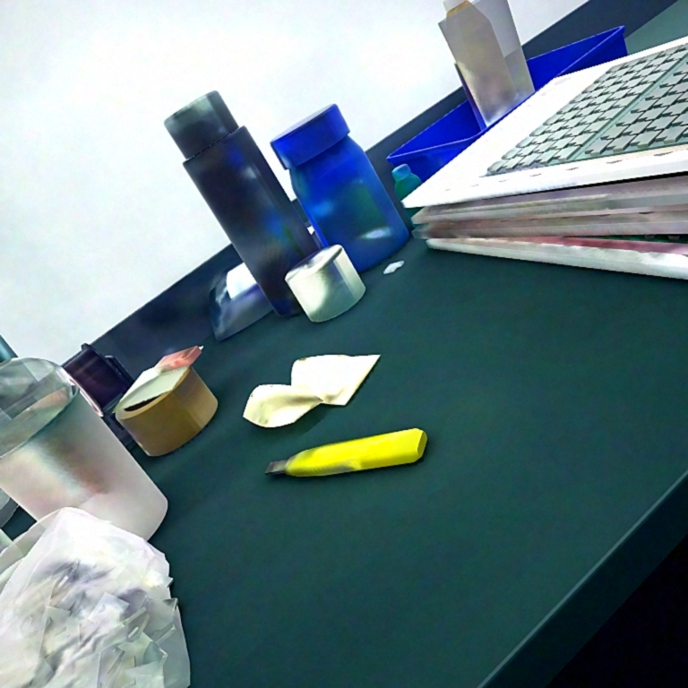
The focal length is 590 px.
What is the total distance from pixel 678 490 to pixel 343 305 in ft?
1.37

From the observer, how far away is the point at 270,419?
490 mm

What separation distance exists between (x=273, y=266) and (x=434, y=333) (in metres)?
0.26

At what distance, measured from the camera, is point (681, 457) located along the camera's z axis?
0.917 feet

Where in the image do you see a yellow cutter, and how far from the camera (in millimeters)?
[406, 450], 372 millimeters

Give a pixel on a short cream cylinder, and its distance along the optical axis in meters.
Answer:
[317,274], 0.624 meters

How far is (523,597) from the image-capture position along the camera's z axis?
261 mm

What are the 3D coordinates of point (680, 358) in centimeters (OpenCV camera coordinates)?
(18.9, 0.8, 33.3)

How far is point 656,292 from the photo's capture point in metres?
0.39

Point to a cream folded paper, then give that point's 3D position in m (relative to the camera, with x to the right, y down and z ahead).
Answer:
(286, 400), at (-0.049, 0.048, 0.498)

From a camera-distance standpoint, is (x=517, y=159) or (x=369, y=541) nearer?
(x=369, y=541)

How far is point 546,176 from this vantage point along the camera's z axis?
1.569 feet

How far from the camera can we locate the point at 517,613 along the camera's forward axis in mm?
256

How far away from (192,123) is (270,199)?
11.2 centimetres

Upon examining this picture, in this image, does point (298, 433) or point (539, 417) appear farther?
point (298, 433)

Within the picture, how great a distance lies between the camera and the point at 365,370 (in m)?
0.50

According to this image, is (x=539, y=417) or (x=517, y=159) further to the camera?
(x=517, y=159)

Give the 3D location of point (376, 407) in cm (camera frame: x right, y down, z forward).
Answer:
(2.5, 4.8, 45.2)

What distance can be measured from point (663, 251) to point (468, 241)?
220 mm

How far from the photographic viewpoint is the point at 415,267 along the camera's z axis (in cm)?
65.0
